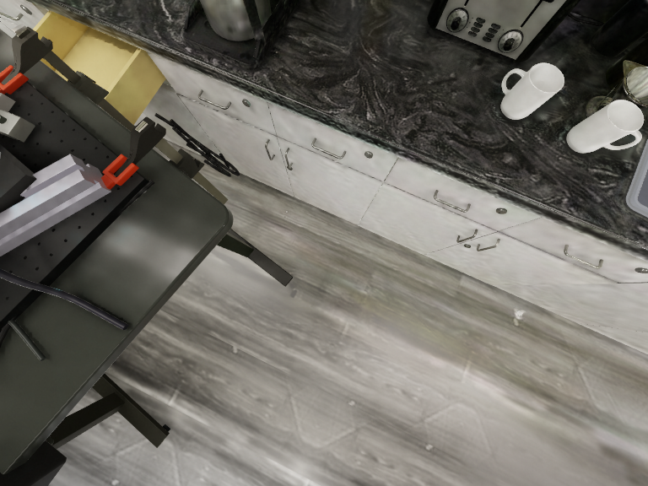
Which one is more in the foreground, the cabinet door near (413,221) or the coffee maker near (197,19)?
the coffee maker
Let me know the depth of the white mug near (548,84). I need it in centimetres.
roughly 54.5 cm
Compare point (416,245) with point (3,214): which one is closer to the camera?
point (3,214)
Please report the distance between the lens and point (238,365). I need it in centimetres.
roughly 128.9 cm
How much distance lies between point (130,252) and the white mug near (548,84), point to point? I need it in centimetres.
roughly 91.6 cm
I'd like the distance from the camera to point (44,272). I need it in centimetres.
roughly 32.2 cm
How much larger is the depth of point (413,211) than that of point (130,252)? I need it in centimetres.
roughly 53.5 cm
